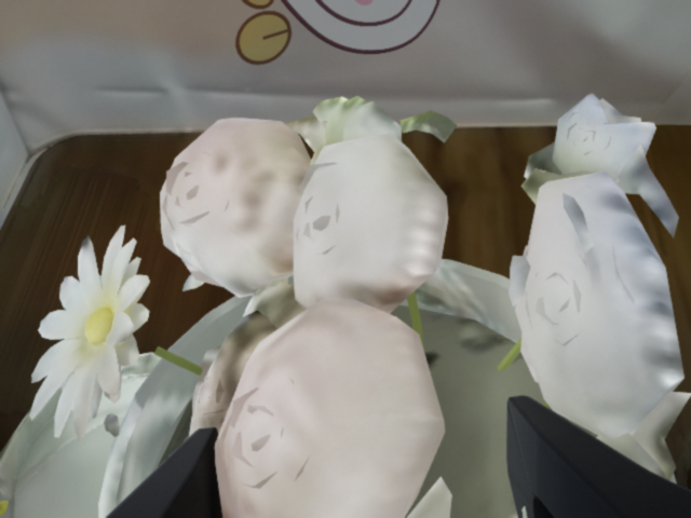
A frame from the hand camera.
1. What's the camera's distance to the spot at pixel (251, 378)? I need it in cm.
~10.4 cm
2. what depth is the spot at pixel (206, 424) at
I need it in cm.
~11.9 cm
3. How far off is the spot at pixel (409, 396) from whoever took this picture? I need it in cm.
~9.3 cm
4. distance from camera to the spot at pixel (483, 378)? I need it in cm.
~13.7 cm
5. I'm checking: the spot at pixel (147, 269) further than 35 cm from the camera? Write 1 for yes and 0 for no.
1
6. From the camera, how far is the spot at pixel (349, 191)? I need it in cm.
~10.4 cm
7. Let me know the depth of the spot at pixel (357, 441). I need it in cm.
~9.1 cm
